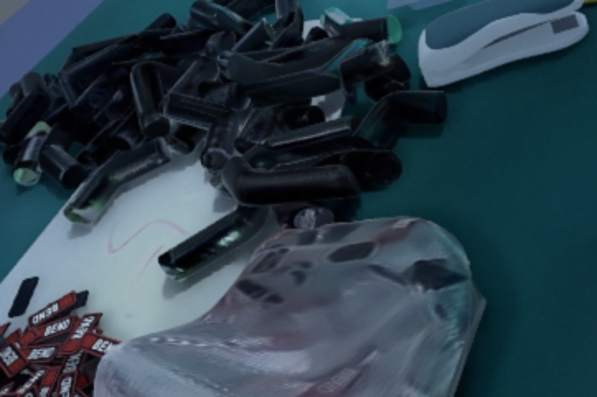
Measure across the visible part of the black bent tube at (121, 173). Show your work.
Actual span ≈ 9.3 cm
Edges: (66, 219), (164, 140)
Apparent span = √((164 − 66)² + (219 − 140)²) = 126 px
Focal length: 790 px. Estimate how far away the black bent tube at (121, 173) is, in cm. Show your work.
Depth = focal length × actual span / apparent span = 790 × 9.3 / 126 = 58.3 cm
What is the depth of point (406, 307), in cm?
39.7
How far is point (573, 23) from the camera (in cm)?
55.6
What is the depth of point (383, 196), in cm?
51.0
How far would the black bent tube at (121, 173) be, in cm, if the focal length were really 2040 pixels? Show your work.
Depth = focal length × actual span / apparent span = 2040 × 9.3 / 126 = 150.6 cm
